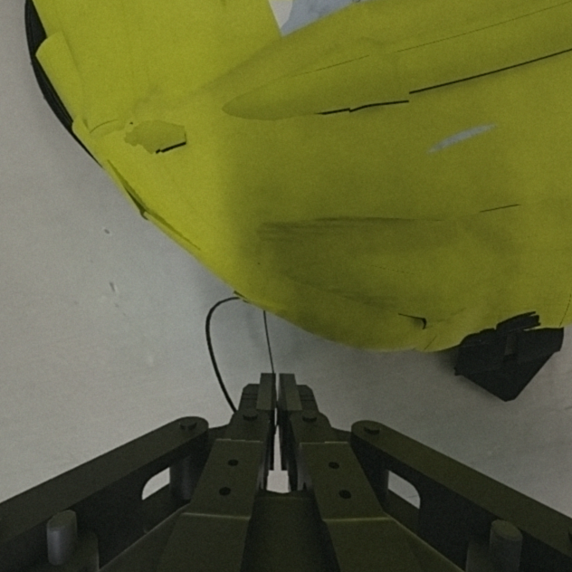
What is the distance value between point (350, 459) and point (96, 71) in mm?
149

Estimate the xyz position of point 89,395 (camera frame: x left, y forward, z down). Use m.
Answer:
(0.118, 0.197, 0.066)

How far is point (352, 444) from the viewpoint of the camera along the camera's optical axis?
10.1cm

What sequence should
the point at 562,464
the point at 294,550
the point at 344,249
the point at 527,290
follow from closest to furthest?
the point at 294,550 < the point at 344,249 < the point at 527,290 < the point at 562,464

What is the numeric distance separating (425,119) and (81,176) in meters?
0.16

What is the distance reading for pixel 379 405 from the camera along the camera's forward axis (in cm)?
20.7

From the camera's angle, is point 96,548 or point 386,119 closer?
point 96,548

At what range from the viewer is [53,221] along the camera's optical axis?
0.565ft

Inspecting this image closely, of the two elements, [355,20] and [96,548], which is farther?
[355,20]

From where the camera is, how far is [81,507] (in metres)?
0.07

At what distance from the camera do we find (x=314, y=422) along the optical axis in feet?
0.34

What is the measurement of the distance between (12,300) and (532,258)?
255 mm

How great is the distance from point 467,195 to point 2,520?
0.519 feet

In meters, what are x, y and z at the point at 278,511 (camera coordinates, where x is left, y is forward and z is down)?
(0.002, 0.070, 0.047)

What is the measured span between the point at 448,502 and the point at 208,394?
0.487 ft

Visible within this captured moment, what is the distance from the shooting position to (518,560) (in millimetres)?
66

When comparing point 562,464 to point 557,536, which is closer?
point 557,536

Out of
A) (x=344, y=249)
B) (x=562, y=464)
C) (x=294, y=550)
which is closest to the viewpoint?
(x=294, y=550)

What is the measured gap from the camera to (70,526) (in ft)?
0.21

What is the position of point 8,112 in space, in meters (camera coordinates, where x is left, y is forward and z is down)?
(0.135, 0.159, -0.084)

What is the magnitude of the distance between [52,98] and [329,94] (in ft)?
0.36

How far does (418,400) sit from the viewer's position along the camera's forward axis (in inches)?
8.17

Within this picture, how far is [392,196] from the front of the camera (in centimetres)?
11.8
